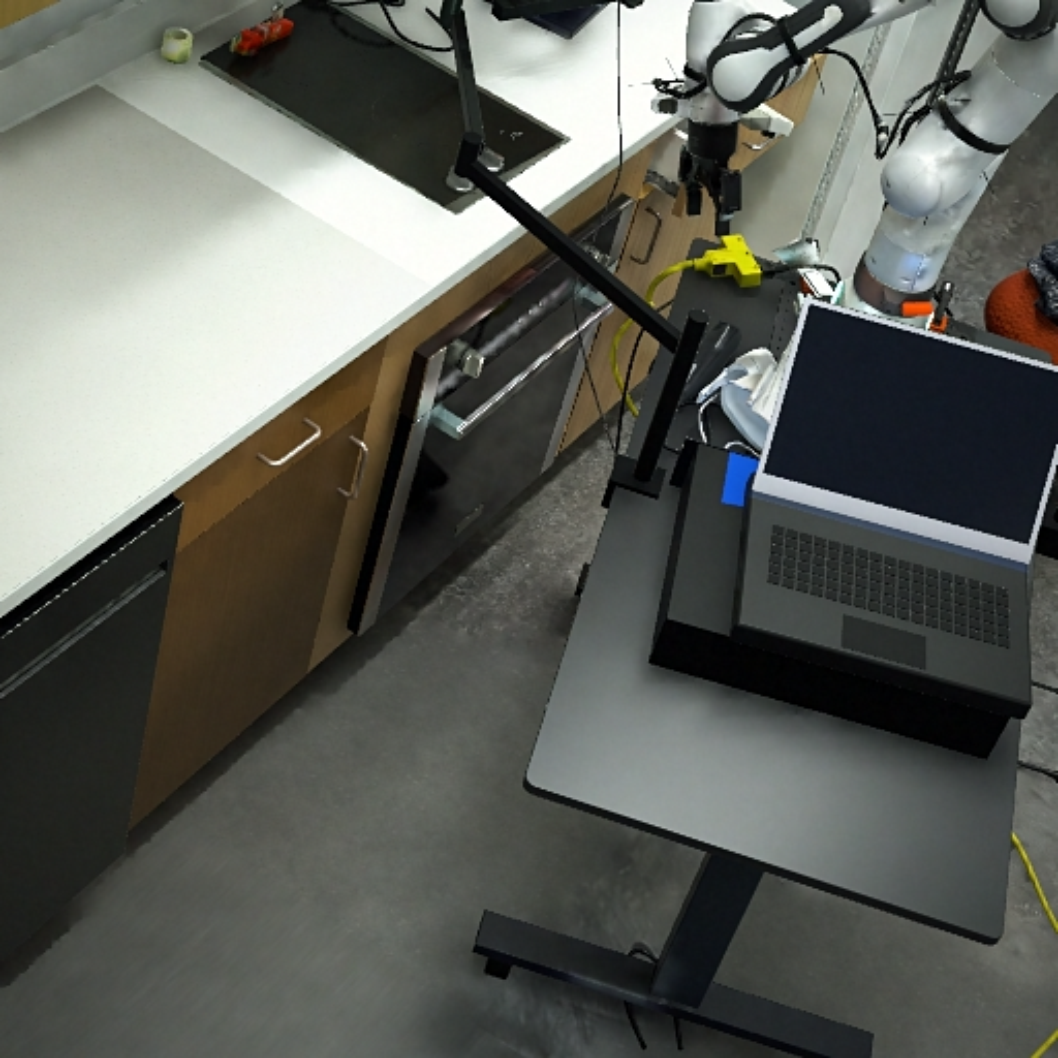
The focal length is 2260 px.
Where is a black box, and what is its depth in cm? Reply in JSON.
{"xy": [703, 511], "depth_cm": 297.2}
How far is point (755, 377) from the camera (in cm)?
318.7
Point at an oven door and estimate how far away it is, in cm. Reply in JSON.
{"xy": [428, 472], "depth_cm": 346.4}
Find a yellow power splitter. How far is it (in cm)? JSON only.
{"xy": [744, 269], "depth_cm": 348.0}
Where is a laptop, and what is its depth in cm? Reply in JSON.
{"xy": [866, 544], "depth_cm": 294.7}
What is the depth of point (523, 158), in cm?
338.1
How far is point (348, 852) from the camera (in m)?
3.490
